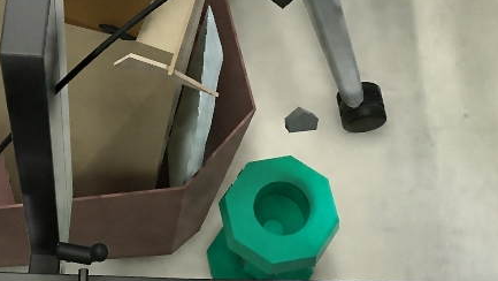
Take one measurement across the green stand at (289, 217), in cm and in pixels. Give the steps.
Actual size ≈ 13.2 cm
Edges: (220, 216), (339, 219)
Apparent size = √((339 − 220)² + (219 − 216)²) = 119 px
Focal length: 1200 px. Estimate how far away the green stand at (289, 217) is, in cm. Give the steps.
Depth = focal length × actual size ÷ apparent size = 1200 × 13.2 ÷ 119 = 133.1 cm
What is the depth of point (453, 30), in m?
1.70
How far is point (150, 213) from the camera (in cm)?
135.5
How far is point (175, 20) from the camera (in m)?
1.04
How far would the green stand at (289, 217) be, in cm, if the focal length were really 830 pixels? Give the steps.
Depth = focal length × actual size ÷ apparent size = 830 × 13.2 ÷ 119 = 92.1 cm
